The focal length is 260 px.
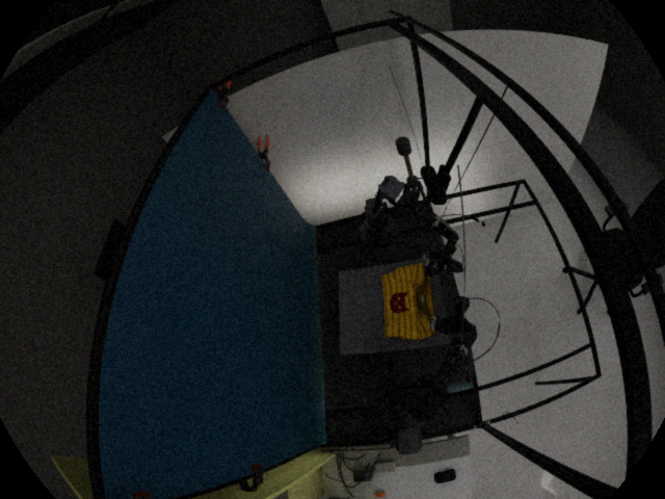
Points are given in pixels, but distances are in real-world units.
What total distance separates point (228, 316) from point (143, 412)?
1.195ft

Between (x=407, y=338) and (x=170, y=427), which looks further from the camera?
(x=407, y=338)

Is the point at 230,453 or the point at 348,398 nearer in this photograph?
the point at 230,453

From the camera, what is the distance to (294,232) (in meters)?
1.299

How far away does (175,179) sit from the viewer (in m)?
0.549

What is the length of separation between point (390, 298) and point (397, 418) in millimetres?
520

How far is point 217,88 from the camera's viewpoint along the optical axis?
0.751 m

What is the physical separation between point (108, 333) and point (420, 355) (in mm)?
1118

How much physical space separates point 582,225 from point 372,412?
3.646ft

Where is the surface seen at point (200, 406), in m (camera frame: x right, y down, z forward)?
(-0.300, 0.357, 0.452)

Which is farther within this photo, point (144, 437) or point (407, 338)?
point (407, 338)

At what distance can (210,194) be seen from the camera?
688 mm

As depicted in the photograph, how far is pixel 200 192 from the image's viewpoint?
0.642 m

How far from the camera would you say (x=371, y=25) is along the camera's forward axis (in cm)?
60.4

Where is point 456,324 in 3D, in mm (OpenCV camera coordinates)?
(448, 272, 825)

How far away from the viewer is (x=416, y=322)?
1010 mm

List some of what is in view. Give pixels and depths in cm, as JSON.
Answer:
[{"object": "board", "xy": [366, 321], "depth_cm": 109.8}]

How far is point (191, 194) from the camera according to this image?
60.7cm
